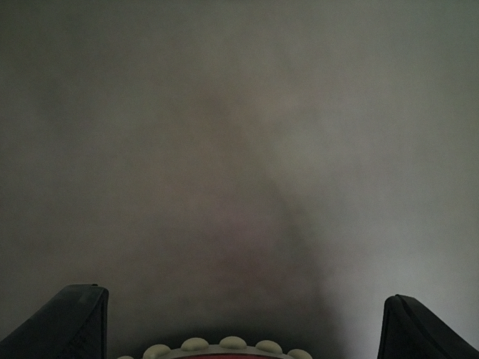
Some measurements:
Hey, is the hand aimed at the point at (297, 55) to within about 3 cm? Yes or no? No
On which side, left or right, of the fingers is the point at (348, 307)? Right
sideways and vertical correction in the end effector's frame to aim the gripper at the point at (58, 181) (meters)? 0.048 m left, 0.020 m up
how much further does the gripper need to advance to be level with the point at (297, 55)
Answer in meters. 0.041 m
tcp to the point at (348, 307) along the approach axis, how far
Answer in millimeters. 60 mm
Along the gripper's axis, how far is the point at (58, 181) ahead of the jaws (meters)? 0.041 m
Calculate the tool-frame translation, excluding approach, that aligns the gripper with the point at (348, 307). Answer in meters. 0.035 m right, 0.032 m down
